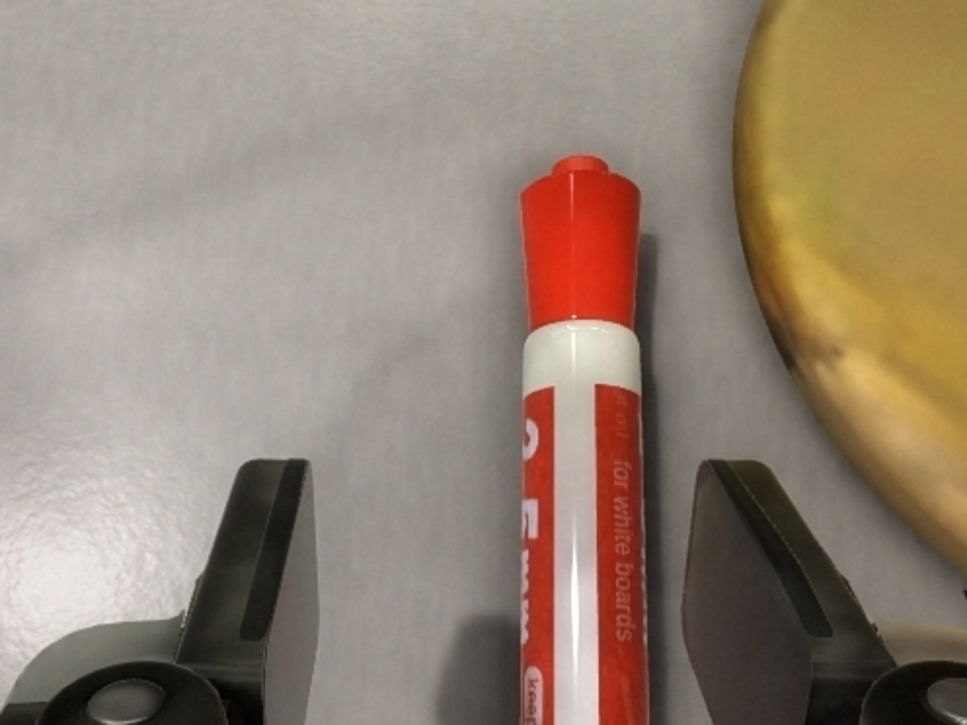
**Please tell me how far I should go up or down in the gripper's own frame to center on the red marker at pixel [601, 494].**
Down: 1.2cm

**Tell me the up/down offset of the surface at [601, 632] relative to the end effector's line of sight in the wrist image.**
Down: 2.6cm

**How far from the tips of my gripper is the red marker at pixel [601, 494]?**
3.9cm

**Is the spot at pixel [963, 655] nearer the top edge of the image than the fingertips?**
No

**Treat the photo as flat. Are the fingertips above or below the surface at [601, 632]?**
Above

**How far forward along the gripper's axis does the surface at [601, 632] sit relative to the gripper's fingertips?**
2.1cm

